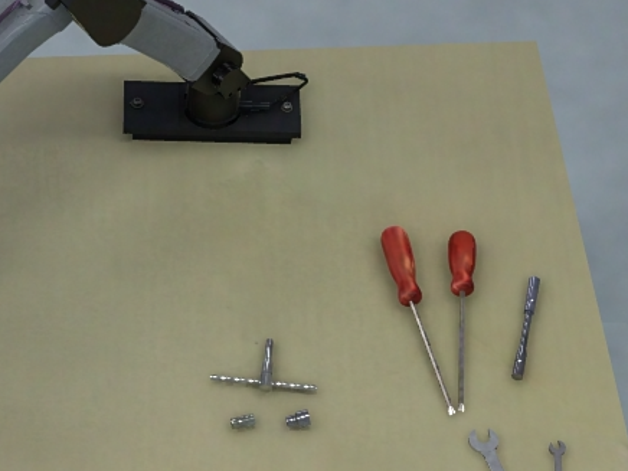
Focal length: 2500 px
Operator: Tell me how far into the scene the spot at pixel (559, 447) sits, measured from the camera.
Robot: 8.9 feet
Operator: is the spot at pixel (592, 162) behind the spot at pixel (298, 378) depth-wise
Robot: Yes
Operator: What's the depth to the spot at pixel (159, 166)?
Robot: 9.5 feet
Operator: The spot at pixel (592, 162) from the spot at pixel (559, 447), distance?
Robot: 4.3 feet
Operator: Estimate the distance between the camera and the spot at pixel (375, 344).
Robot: 9.1 feet
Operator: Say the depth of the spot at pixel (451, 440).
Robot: 8.9 feet
